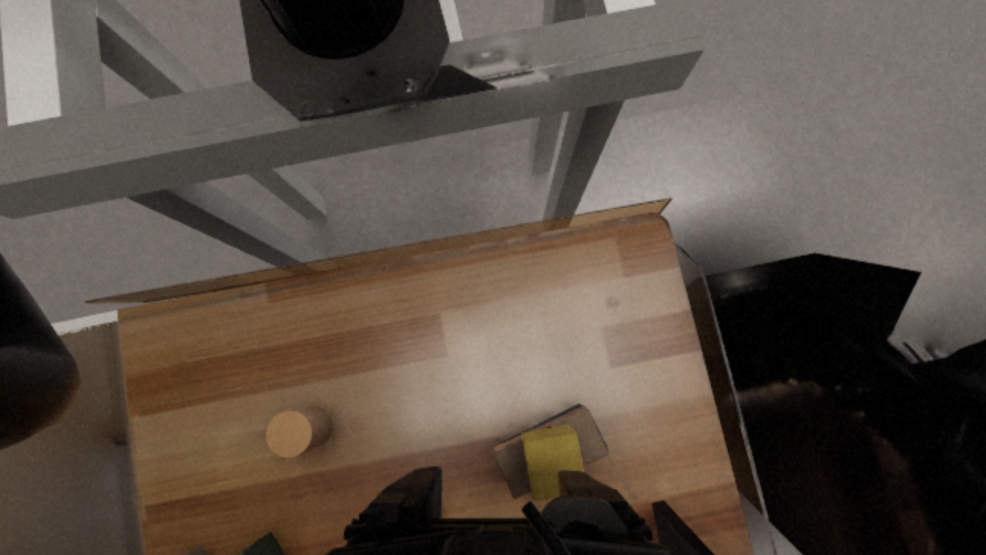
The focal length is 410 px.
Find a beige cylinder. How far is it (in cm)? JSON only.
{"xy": [314, 430], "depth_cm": 25.1}
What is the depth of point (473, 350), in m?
0.283
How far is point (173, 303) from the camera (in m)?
0.288
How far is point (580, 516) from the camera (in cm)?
12.5
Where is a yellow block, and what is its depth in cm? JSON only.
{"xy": [540, 447], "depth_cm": 20.5}
